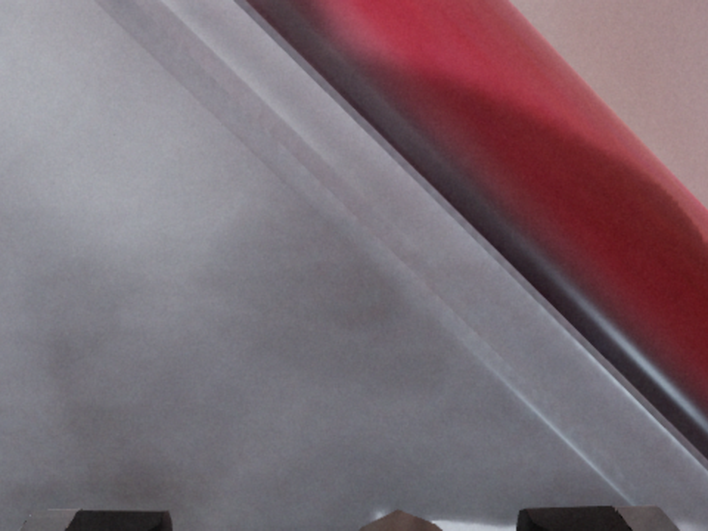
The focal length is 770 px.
Measured from the camera, the surface at (x=573, y=518) is 82 millimeters away.
Measured from the camera, the surface at (x=161, y=515) is 81 millimeters away.
Measured from the camera, the surface at (x=105, y=530) is 78 millimeters away.
Measured from the camera, the surface at (x=151, y=512) is 82 millimeters away.
Measured from the camera, the surface at (x=61, y=527) is 78 millimeters away.
Measured from the camera, the surface at (x=394, y=525) is 69 millimeters away.
The depth of the surface at (x=667, y=524) is 80 millimeters.
